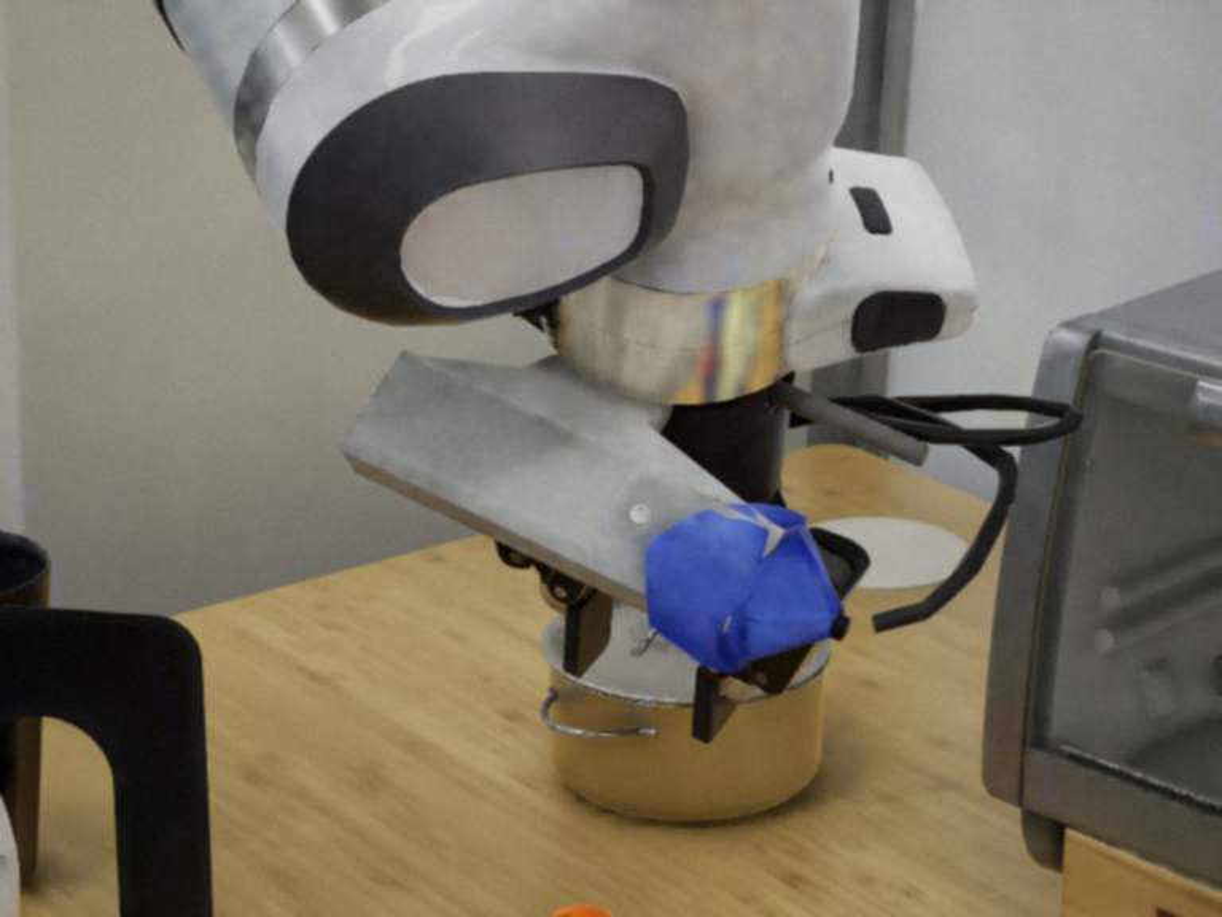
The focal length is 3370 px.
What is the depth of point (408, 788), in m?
1.40
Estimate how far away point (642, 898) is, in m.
1.31
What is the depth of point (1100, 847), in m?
1.22
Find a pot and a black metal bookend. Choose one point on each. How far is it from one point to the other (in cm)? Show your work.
Pot: pixel (648, 744), depth ≈ 136.0 cm
Black metal bookend: pixel (42, 672), depth ≈ 119.2 cm
Difference in the image plane ≈ 22.0 cm
Depth difference = 136.0 - 119.2 = 16.8 cm
Straight-line distance = √(difference in the image plane² + depth difference²) = √(22.0² + 16.8²) = 27.7 cm
